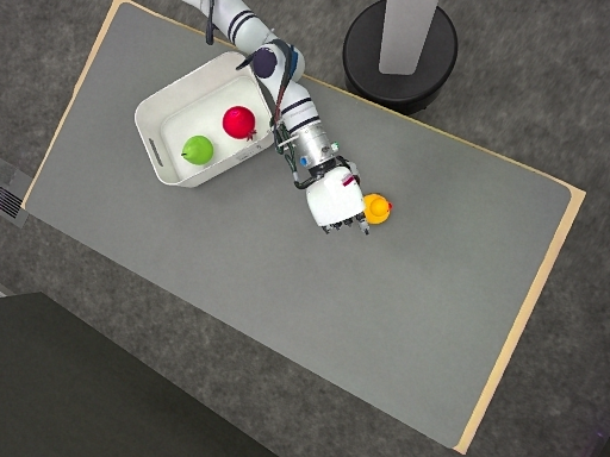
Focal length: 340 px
<question>Could you tell me how far apart the green pear located at (201, 152) and the spot at pixel (41, 379) really are? A rough figure will do.</question>
<answer>Around 1.14 m.</answer>
<question>At what distance from the camera does the green pear located at (201, 152) appear? A rough figure will do.</question>
<answer>Somewhere near 0.78 m.</answer>
<question>Compute the norm of the vector from the spot at pixel (388, 406) to the spot at pixel (440, 318). A rough figure will do.</question>
<answer>Approximately 0.22 m.</answer>
<question>In terms of distance to the camera, which is greater: the spot at pixel (440, 318) or the spot at pixel (212, 0)?</question>
<answer>That would be the spot at pixel (440, 318).</answer>
